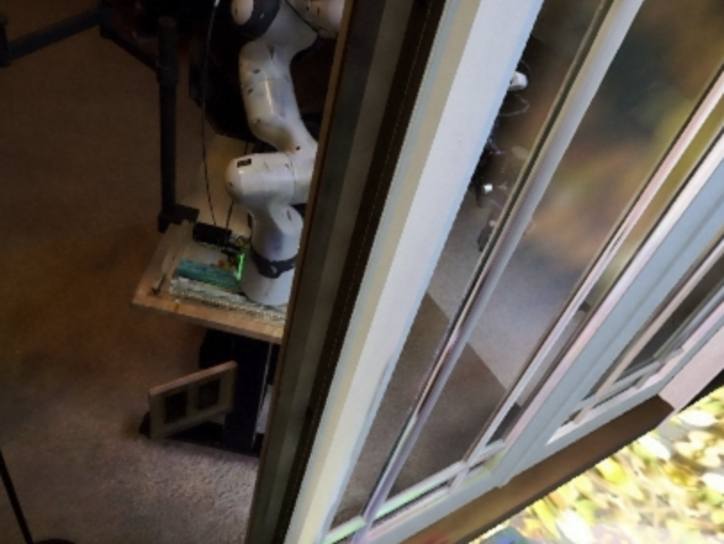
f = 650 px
In this image, the depth of the spot at pixel (646,193) is roughly 1.14 m.
The spot at pixel (646,193) and the spot at pixel (68,368) are 1.90 m apart.
In the comparison between the spot at pixel (131,502) and the spot at pixel (377,489), the closer to the camera is the spot at pixel (377,489).
Looking through the camera, the spot at pixel (323,284) is about 0.85 m away.
Looking through the camera, the spot at pixel (608,371) is about 2.04 m away.
Of the spot at pixel (68,368) and the spot at pixel (271,175), the camera is closer to the spot at pixel (271,175).
